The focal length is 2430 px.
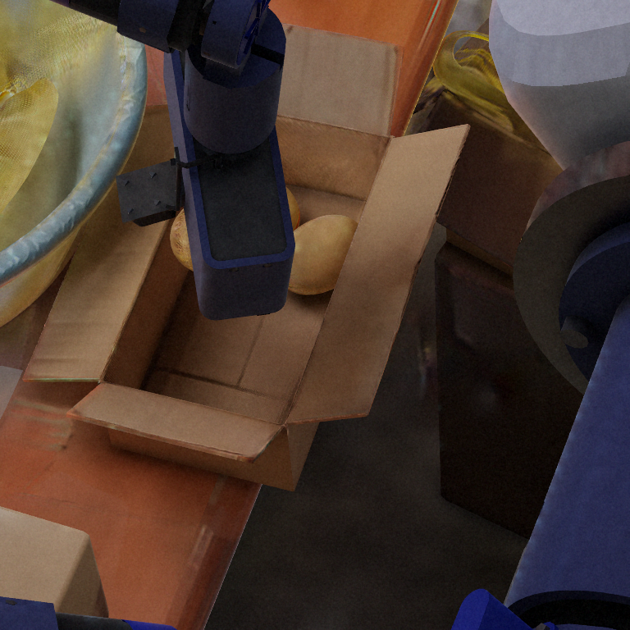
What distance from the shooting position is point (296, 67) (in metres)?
1.448

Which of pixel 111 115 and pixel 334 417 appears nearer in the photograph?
pixel 334 417

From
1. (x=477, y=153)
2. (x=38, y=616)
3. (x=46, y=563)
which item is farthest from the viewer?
(x=477, y=153)

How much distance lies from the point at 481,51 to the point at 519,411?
36.1cm

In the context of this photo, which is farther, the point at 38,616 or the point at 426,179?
the point at 426,179

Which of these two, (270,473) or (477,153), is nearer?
(270,473)

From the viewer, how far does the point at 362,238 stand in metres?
1.399

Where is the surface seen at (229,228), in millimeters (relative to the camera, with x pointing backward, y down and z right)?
(-1212, -43, -43)

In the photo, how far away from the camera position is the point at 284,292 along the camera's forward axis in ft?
4.139

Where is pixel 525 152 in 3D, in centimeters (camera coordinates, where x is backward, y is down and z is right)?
(-171.9, -11.5, 14.9)

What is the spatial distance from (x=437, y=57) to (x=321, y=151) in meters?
0.266

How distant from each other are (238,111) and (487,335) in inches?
31.85

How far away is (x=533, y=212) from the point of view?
780 mm

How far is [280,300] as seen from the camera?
1270mm

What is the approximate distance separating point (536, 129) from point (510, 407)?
1.219 m

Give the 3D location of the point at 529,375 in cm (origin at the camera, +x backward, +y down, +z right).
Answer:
(-194.9, 4.8, 17.2)

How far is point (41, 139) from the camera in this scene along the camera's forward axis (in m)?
1.483

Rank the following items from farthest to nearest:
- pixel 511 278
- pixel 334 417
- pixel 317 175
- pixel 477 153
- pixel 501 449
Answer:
pixel 501 449, pixel 511 278, pixel 477 153, pixel 317 175, pixel 334 417

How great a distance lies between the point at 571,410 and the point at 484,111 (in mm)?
335

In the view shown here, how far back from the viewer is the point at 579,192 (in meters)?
0.748

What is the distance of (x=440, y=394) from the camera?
80.81 inches

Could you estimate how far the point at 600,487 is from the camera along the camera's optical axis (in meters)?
0.707

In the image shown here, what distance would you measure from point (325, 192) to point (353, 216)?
0.026 m
